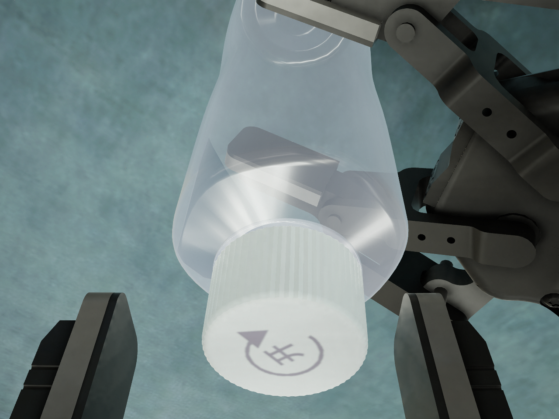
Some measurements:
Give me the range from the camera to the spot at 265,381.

11.2 cm.

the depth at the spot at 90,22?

24.8 cm.

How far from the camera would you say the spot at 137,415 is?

44.8 cm.

